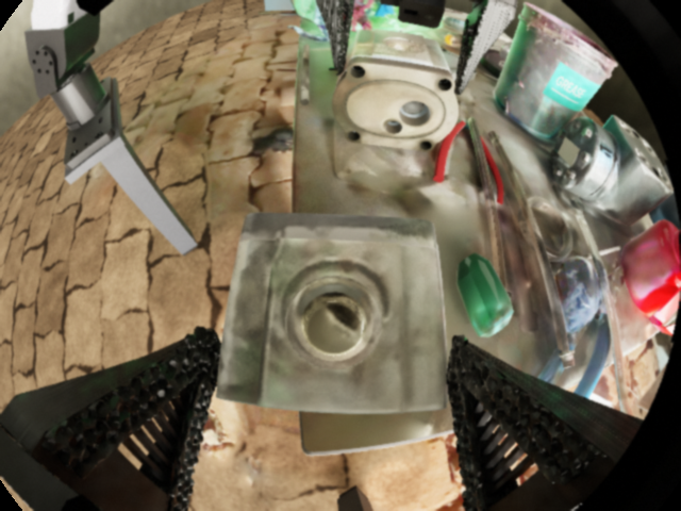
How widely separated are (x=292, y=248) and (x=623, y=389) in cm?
26.0

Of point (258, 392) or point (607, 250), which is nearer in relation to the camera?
point (258, 392)

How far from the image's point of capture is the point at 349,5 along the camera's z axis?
159 millimetres

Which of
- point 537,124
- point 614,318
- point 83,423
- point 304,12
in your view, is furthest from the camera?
point 304,12

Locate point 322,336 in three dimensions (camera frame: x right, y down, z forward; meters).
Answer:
(-0.007, 0.030, 0.102)

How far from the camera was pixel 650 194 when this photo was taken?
0.15 metres

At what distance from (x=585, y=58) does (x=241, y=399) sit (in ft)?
1.23

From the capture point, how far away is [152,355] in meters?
0.06

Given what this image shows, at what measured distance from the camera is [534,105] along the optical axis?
0.24 metres

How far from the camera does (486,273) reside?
0.16m

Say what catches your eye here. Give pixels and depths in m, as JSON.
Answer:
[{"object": "small green capsule", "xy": [485, 294], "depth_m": 0.152}, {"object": "red handled pliers", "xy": [446, 143], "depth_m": 0.229}, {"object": "combination spanner", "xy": [614, 327], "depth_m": 0.145}, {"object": "large open bucket", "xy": [533, 67], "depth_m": 0.207}]

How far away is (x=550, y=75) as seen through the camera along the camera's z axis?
19.6 centimetres

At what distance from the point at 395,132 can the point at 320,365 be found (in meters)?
0.20

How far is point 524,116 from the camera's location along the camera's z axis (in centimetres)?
26.0

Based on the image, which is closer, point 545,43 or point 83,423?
point 83,423

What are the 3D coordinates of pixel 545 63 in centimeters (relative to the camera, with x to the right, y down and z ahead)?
(21.7, -20.3, 19.1)

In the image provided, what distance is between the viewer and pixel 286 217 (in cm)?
10.4

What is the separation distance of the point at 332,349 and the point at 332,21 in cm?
19.8
